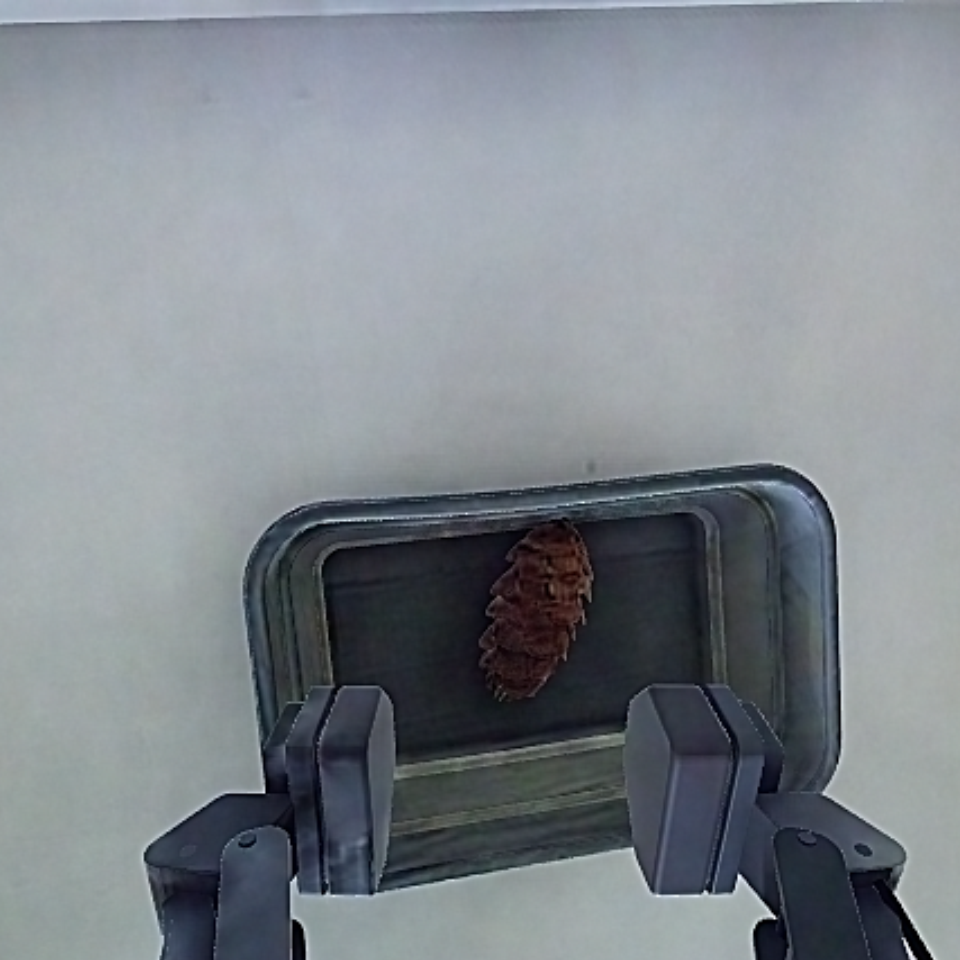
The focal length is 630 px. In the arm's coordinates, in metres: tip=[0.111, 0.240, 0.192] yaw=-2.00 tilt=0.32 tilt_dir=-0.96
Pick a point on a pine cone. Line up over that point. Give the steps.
Pine cone: pixel (542, 583)
Spot straight below the gripper: (457, 634)
Gap right in the picture ≈ 0.024 m
Gap up in the picture ≈ 0.022 m
Picture right, in the arm's axes = (cos(yaw), sin(yaw)) = (cos(-2.00), sin(-2.00)) = (-0.416, -0.909)
Picture up, in the arm's axes = (-sin(yaw), cos(yaw)) = (0.909, -0.416)
Move = gap right * picture right + gap up * picture up = 0.024 * (-0.416, -0.909) + 0.022 * (0.909, -0.416) = (0.010, -0.031) m
New position = tip + move = (0.111, 0.240) + (0.010, -0.031) = (0.121, 0.209) m
Distance to move = sqrt(0.010^2 + (-0.031)^2) = 0.033 m
Lined up to begin with (within 0.02 m)? 0.033 >= 0.02, so no
